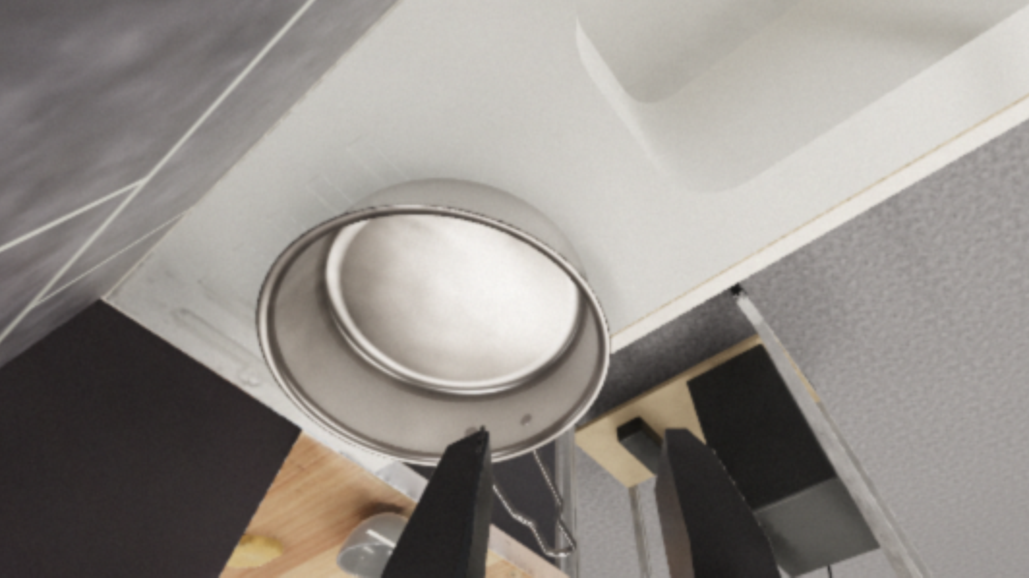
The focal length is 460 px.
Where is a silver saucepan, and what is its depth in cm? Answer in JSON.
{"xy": [455, 304], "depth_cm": 15.6}
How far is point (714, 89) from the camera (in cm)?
19.5
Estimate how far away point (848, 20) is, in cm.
16.5
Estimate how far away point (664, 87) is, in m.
0.219
